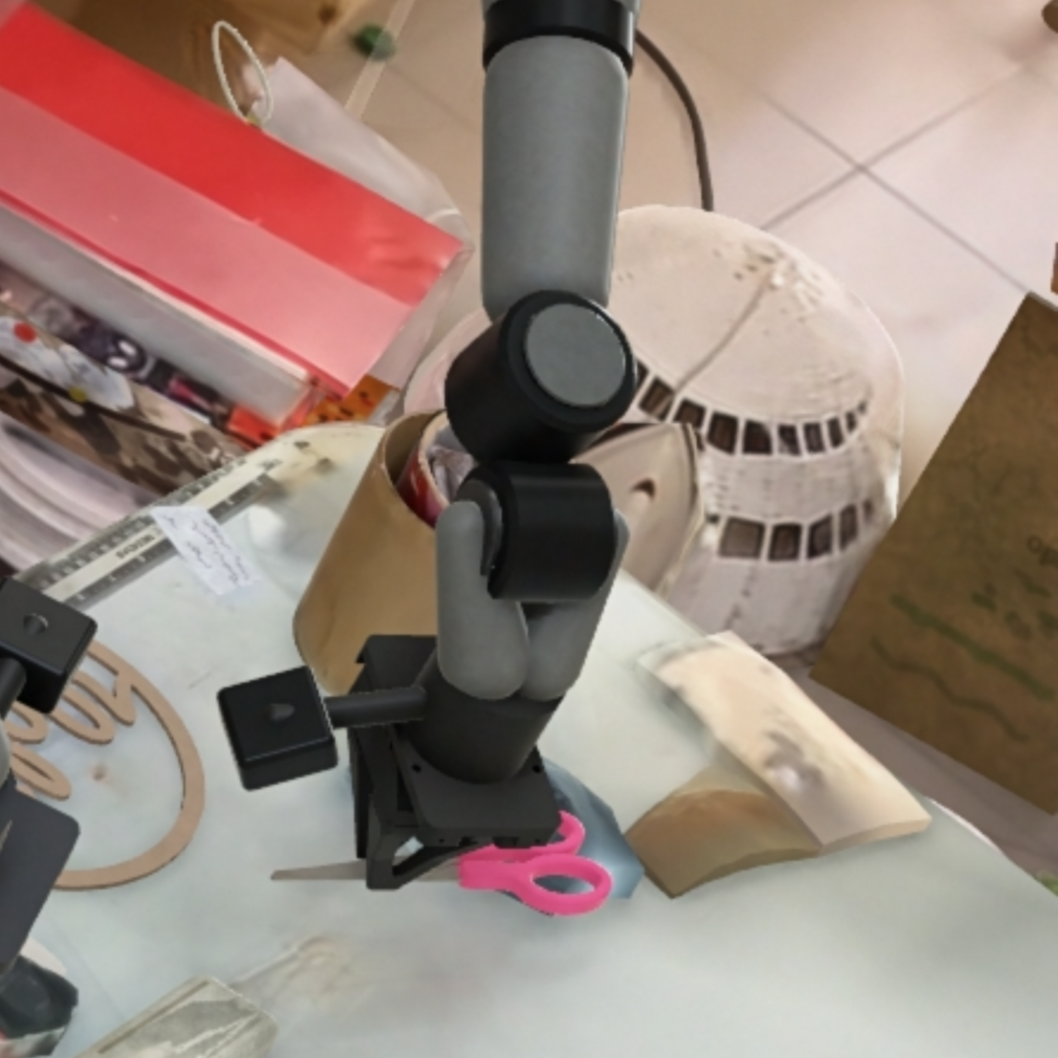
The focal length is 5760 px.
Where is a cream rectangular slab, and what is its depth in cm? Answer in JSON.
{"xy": [857, 811], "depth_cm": 271.6}
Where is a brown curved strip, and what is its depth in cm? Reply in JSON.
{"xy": [740, 838], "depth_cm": 266.6}
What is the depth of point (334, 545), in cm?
265.8
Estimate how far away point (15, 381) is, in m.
3.63
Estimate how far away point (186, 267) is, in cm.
362.8
